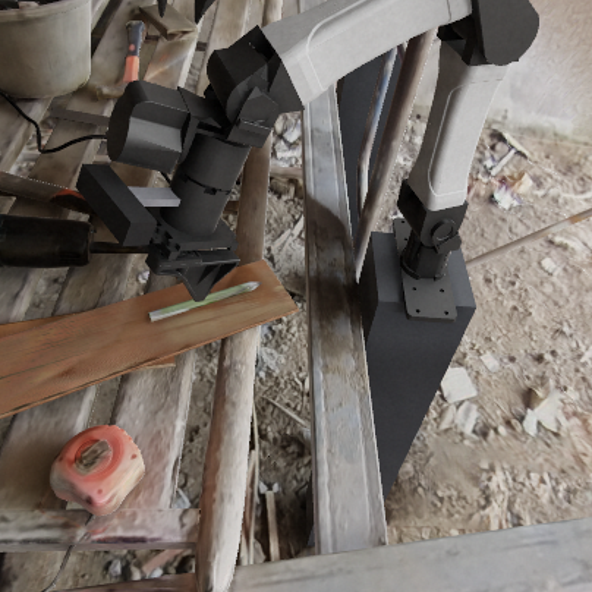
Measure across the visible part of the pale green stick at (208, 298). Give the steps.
Actual size ≈ 14.2 cm
Opposite edges: (149, 317), (262, 282)
Size in pixels = √((262 - 149)² + (317 - 282)²) = 118 px
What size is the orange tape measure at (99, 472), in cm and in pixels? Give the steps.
Actual size ≈ 7.6 cm
Opposite edges: (69, 440), (124, 498)
Size in pixels = √((124 - 69)² + (498 - 440)²) = 80 px
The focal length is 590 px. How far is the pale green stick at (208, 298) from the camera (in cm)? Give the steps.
Depth = focal length · actual size / size in pixels = 590 · 14.2 / 118 = 71.0 cm
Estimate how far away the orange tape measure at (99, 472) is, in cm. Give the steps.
Depth = focal length · actual size / size in pixels = 590 · 7.6 / 80 = 56.0 cm
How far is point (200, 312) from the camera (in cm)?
71.2
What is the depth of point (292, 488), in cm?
153.2
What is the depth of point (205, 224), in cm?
58.3
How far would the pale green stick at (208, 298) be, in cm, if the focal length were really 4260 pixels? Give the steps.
Depth = focal length · actual size / size in pixels = 4260 · 14.2 / 118 = 512.6 cm
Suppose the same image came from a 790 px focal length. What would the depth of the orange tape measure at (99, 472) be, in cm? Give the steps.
Depth = focal length · actual size / size in pixels = 790 · 7.6 / 80 = 75.0 cm
